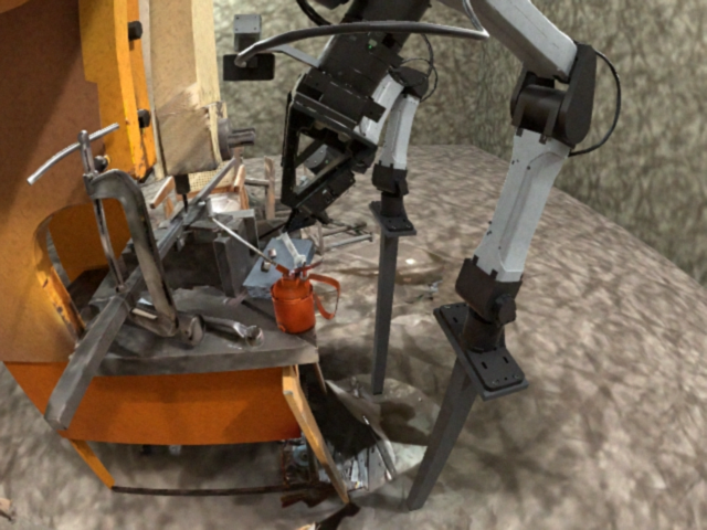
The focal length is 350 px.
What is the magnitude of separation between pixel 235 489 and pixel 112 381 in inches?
23.91

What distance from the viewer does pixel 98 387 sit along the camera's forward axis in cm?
59.0

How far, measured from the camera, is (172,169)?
1.758 feet

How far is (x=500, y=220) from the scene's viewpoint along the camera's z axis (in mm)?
418

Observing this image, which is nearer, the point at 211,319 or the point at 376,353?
the point at 211,319

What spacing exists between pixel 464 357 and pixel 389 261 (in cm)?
53.9

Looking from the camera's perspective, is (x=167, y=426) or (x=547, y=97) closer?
(x=547, y=97)

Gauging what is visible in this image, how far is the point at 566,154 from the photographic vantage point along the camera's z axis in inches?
14.30

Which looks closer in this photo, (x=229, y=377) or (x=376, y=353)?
(x=229, y=377)

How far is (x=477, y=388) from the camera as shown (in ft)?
1.542

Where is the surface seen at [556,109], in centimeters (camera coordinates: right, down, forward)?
(23.3, -17.8, 32.6)

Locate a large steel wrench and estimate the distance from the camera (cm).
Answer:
(221,322), 56.1 cm

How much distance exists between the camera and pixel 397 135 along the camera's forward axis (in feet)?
2.725

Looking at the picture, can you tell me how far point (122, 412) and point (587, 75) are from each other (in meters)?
1.050

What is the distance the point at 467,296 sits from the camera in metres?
0.468

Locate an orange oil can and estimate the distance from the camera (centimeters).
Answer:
(292, 313), 56.1 centimeters

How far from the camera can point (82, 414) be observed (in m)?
0.628

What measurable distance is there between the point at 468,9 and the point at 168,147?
514 mm

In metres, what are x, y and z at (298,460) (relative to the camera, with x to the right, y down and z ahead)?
(-0.189, 0.679, 1.067)
